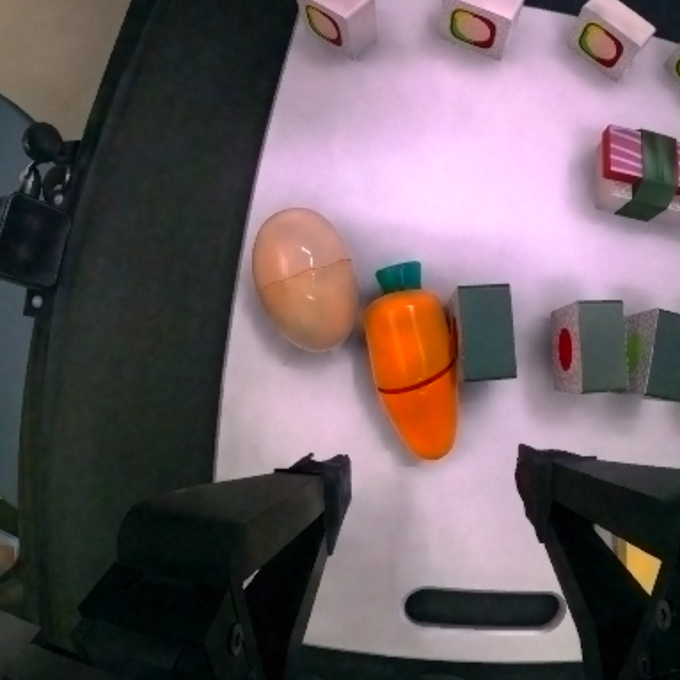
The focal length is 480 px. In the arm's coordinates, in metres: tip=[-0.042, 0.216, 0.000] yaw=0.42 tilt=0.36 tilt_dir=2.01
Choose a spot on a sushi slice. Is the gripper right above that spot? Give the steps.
Sushi slice: at (595, 334)
Spot straight below the gripper: (425, 440)
Gap right in the picture ≈ 0.066 m
Gap up in the picture ≈ 0.040 m
Picture right, in the arm's axes = (cos(yaw), sin(yaw)) = (cos(0.42), sin(0.42)) = (0.913, 0.408)
Picture up, in the arm's axes = (-sin(yaw), cos(yaw)) = (-0.408, 0.913)
Move = gap right · picture right + gap up · picture up = 0.066 · (0.913, 0.408) + 0.040 · (-0.408, 0.913) = (0.044, 0.063) m
Target = tip + move = (-0.042, 0.216) + (0.044, 0.063) = (0.002, 0.279) m
Length of the move = √(0.044² + 0.063²) = 0.077 m
Lined up (within 0.02 m)? 0.077 ≥ 0.02, so no
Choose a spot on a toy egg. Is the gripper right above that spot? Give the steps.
Toy egg: at (295, 244)
Spot straight below the gripper: (425, 440)
Gap right in the picture ≈ -0.049 m
Gap up in the picture ≈ 0.074 m
Picture right, in the arm's axes = (cos(yaw), sin(yaw)) = (cos(0.42), sin(0.42)) = (0.913, 0.408)
Picture up, in the arm's axes = (-sin(yaw), cos(yaw)) = (-0.408, 0.913)
Move = gap right · picture right + gap up · picture up = -0.049 · (0.913, 0.408) + 0.074 · (-0.408, 0.913) = (-0.075, 0.048) m
Target = tip + move = (-0.042, 0.216) + (-0.075, 0.048) = (-0.117, 0.264) m
Length of the move = √((-0.075)² + 0.048²) = 0.089 m
Lined up (within 0.02 m)? 0.089 ≥ 0.02, so no
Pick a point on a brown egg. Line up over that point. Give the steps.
Brown egg: at (302, 316)
Spot straight below the gripper: (425, 440)
Gap right in the picture ≈ -0.047 m
Gap up in the picture ≈ 0.047 m
Picture right, in the arm's axes = (cos(yaw), sin(yaw)) = (cos(0.42), sin(0.42)) = (0.913, 0.408)
Picture up, in the arm's axes = (-sin(yaw), cos(yaw)) = (-0.408, 0.913)
Move = gap right · picture right + gap up · picture up = -0.047 · (0.913, 0.408) + 0.047 · (-0.408, 0.913) = (-0.062, 0.024) m
Target = tip + move = (-0.042, 0.216) + (-0.062, 0.024) = (-0.104, 0.240) m
Length of the move = √((-0.062)² + 0.024²) = 0.066 m
Lined up already (within 0.02 m)? 0.066 ≥ 0.02, so no
